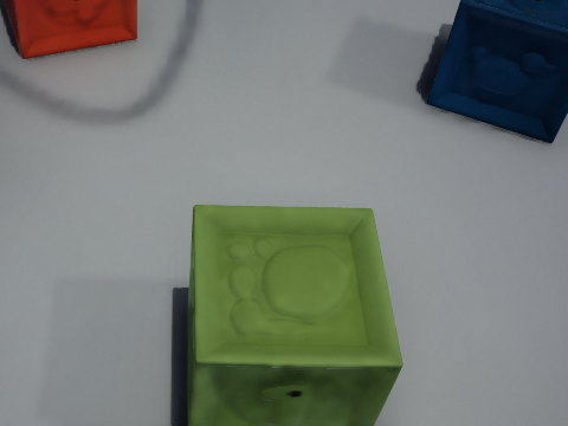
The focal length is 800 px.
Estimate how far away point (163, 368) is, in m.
0.261
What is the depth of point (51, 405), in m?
0.251
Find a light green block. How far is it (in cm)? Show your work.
Pixel: (268, 362)
Edge pixels: (188, 315), (394, 315)
Size in pixels = 394 − 188 = 206 px
Real size ≈ 5.5 cm
Distance from the camera = focal length × real size ÷ size in pixels = 800 × 5.5 ÷ 206 = 21.4 cm
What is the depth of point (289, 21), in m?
0.388
